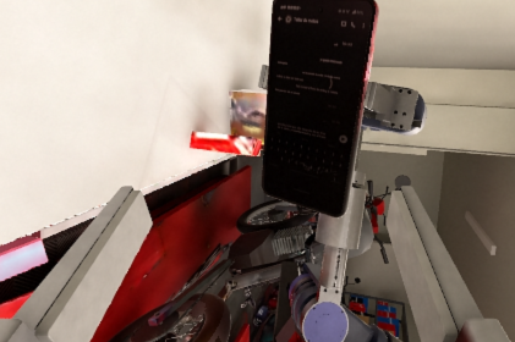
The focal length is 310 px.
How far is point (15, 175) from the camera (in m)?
0.230
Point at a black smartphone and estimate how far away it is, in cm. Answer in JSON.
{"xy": [311, 101], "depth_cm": 23.8}
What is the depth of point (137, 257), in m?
1.565
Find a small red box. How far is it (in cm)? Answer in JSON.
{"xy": [251, 147], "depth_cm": 42.5}
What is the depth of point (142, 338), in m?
1.299
